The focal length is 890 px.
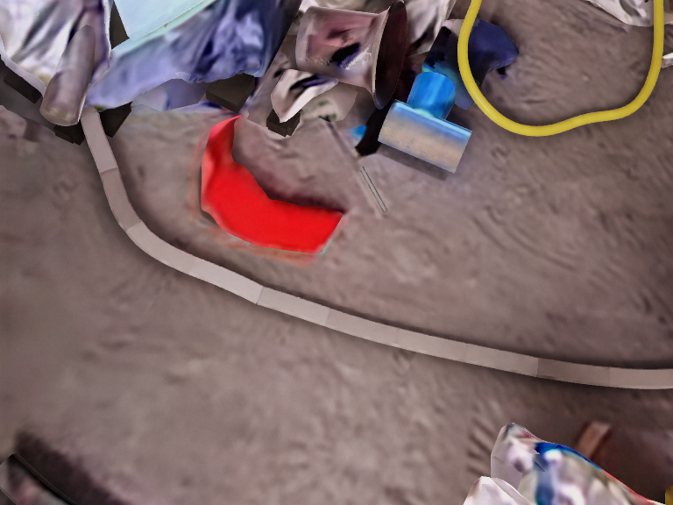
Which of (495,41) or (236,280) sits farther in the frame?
(495,41)

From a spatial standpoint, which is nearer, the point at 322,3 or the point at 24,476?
the point at 24,476

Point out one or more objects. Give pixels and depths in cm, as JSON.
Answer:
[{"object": "blue cloth", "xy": [201, 32], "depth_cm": 61.3}]

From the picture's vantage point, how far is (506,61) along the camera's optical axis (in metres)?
0.664

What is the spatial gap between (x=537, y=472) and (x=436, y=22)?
1.174ft

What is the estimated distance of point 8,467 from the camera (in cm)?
51.3

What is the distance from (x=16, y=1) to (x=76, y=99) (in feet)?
0.235

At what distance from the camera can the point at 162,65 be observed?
0.618 m

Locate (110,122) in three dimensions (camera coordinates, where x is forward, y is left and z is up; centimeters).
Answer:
(62.6, 15.8, 9.1)

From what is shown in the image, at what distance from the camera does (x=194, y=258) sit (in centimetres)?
58.2

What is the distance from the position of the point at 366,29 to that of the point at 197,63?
0.118 m

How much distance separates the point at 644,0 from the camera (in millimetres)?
720

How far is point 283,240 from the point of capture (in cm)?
60.4

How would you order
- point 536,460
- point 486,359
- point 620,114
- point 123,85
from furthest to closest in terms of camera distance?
point 620,114 > point 123,85 > point 486,359 > point 536,460

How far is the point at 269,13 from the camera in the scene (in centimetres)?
62.2

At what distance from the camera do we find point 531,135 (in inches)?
25.44

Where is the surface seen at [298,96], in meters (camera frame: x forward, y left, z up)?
(0.629, 0.027, 0.110)

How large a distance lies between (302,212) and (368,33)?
0.426 ft
